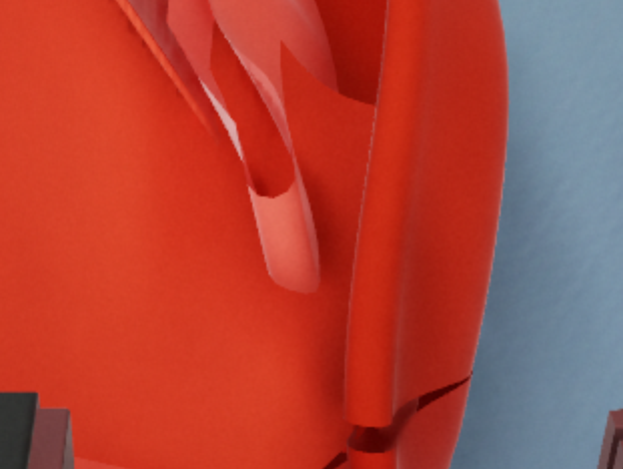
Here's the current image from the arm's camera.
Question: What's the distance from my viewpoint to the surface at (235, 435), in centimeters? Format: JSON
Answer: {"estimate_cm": 19.7}

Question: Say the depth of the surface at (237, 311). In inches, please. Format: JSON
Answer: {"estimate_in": 8.3}

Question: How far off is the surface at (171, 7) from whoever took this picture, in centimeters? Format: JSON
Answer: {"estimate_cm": 21.7}

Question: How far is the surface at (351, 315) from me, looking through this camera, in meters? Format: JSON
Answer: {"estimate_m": 0.203}

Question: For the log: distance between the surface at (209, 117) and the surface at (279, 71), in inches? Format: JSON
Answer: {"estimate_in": 0.7}

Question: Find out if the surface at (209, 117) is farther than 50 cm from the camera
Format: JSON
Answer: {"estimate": false}

